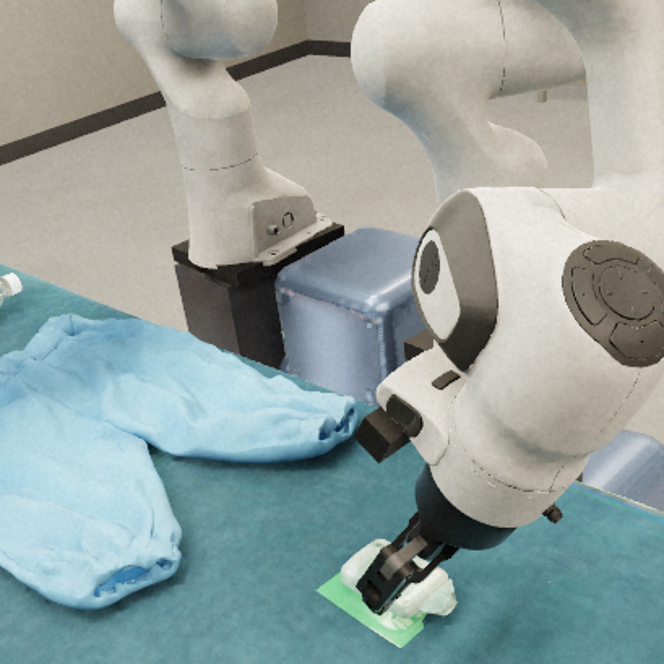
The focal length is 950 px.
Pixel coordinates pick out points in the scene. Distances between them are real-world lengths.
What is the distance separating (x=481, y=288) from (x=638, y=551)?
0.361m

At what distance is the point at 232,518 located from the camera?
878 mm

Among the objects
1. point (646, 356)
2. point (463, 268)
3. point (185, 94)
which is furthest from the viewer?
point (185, 94)

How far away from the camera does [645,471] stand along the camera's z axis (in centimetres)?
145.1

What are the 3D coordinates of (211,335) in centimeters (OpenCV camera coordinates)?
(-18.3, 0.5, 144.1)

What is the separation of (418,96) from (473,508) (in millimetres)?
444

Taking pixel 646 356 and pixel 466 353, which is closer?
pixel 646 356

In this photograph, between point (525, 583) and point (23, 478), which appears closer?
point (525, 583)

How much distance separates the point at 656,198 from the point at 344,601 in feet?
1.288

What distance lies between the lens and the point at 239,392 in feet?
3.383

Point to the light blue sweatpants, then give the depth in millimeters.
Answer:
[85, 539], 823 millimeters

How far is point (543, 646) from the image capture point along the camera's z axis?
0.700 m

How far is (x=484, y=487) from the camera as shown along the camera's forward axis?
1.859ft

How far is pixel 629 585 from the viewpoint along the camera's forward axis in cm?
74.6

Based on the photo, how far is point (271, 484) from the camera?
919mm

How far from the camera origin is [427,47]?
2.834 ft

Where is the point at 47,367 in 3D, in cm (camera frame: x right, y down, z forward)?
(-34.0, 4.3, 112.6)

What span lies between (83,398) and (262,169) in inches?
17.93
